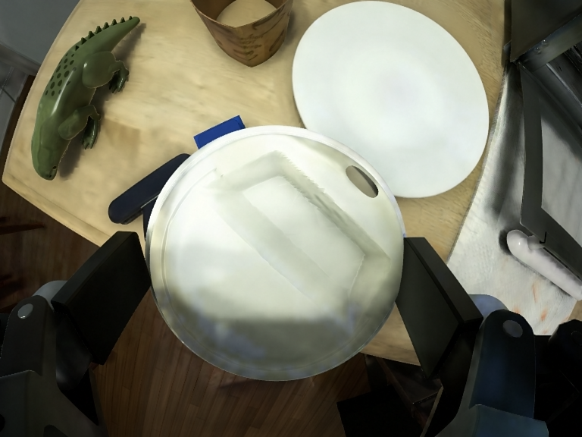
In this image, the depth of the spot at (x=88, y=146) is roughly 0.19 m.
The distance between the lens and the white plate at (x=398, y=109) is 0.19 m.
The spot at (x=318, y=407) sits 1.16 m from the camera.
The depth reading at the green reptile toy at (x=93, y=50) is 0.14 m.
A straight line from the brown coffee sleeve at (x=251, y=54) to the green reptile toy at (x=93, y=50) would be 0.13 m long.
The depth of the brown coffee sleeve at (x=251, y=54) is 0.17 m.
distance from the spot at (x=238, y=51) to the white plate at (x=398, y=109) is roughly 0.13 m
